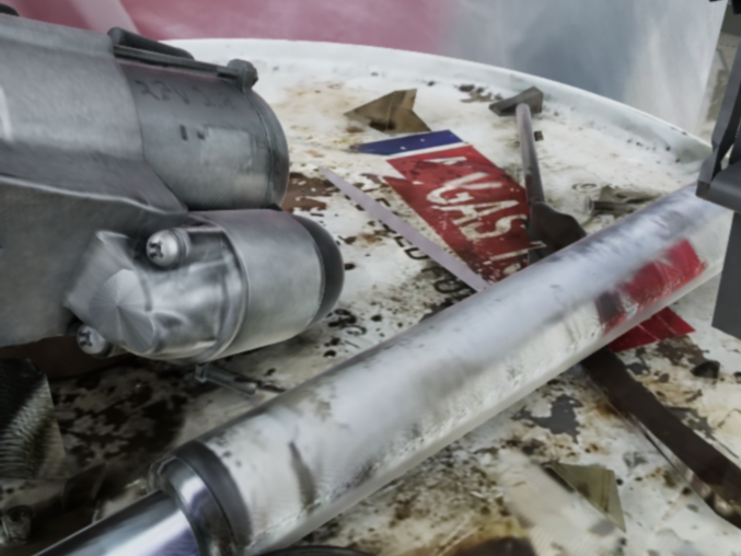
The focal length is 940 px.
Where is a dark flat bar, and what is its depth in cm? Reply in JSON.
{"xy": [686, 452], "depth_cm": 31.0}
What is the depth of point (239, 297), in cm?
29.8
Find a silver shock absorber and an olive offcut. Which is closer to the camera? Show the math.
Silver shock absorber: pixel (285, 491), depth ≈ 25.4 cm
Olive offcut: pixel (580, 478), depth ≈ 30.2 cm
Depths: 25.4 < 30.2
Closer to the camera: silver shock absorber
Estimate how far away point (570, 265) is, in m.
0.340
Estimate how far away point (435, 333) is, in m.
0.302
